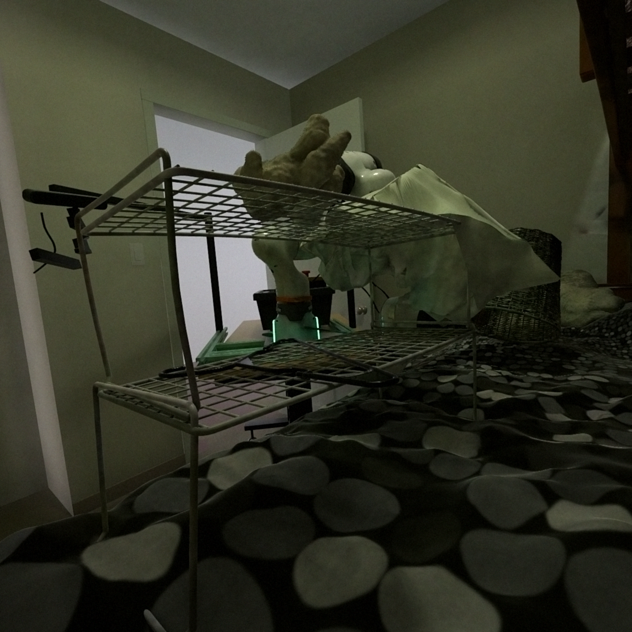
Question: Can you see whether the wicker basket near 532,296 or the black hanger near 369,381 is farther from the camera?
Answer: The wicker basket.

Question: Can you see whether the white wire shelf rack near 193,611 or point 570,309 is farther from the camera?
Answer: Point 570,309.

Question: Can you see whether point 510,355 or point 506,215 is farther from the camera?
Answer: Point 506,215.

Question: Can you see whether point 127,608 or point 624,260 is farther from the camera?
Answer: Point 624,260.

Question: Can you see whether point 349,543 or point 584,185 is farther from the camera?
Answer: Point 584,185.

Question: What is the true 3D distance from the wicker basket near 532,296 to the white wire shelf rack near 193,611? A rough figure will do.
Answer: About 0.95 meters.

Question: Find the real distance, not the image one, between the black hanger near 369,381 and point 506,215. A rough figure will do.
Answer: About 1.94 meters.

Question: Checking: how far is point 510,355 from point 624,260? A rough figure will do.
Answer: About 0.91 meters.

